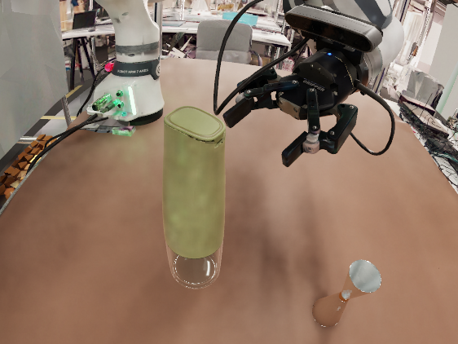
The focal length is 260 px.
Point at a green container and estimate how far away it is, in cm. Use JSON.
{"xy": [204, 193], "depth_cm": 22.2}
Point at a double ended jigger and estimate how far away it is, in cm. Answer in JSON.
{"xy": [358, 271], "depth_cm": 28.1}
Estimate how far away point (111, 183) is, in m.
0.458
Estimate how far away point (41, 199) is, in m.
0.397
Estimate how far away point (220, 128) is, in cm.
20.4
